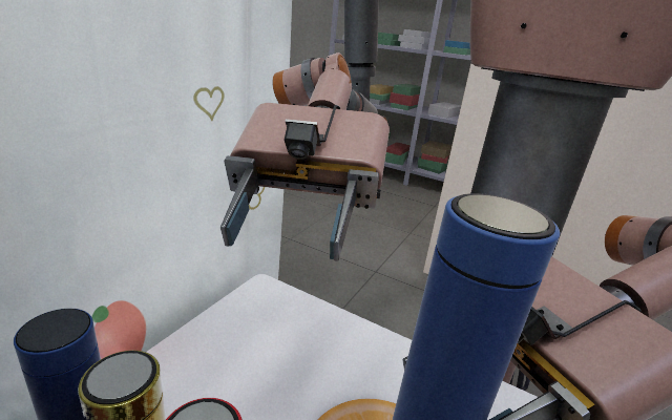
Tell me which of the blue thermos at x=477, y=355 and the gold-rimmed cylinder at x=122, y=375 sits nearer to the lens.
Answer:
blue thermos
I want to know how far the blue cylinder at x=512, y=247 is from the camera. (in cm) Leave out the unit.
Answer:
20.5
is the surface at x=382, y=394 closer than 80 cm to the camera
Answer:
Yes
